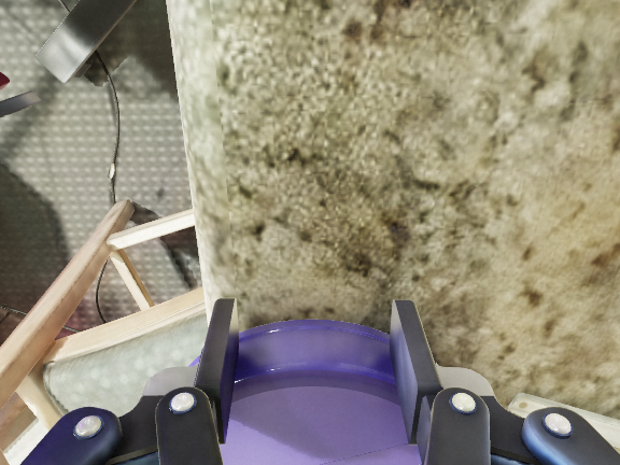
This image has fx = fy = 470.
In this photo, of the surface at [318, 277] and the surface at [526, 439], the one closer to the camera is the surface at [526, 439].
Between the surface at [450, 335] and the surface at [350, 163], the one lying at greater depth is the surface at [450, 335].
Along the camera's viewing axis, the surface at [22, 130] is 109.6 cm out.
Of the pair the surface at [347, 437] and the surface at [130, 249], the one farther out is the surface at [130, 249].
